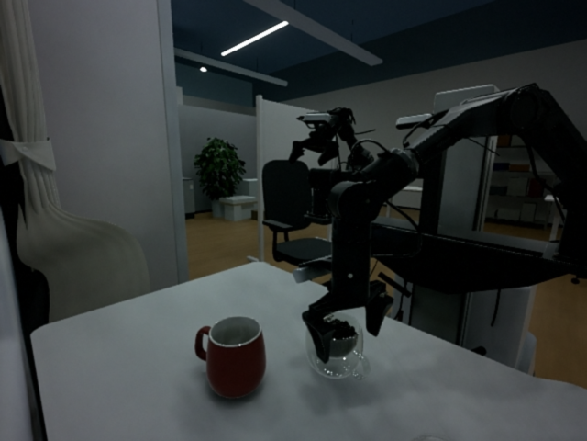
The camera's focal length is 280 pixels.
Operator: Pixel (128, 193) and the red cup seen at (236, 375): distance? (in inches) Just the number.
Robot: 56.7
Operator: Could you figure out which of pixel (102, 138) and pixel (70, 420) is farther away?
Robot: pixel (102, 138)
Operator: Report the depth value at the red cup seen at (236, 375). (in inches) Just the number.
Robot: 15.6
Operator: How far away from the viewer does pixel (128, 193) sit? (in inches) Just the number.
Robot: 59.9
